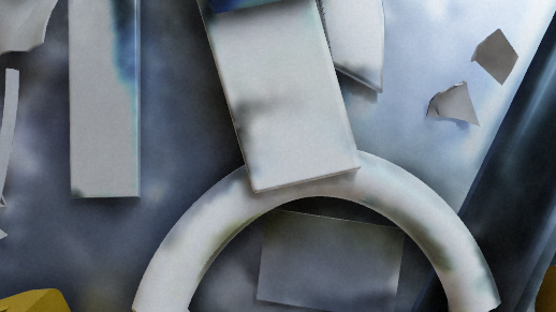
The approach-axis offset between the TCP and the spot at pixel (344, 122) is 10 mm.
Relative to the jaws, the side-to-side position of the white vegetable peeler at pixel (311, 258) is 1 mm right.
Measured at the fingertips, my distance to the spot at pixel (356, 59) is 48 mm.
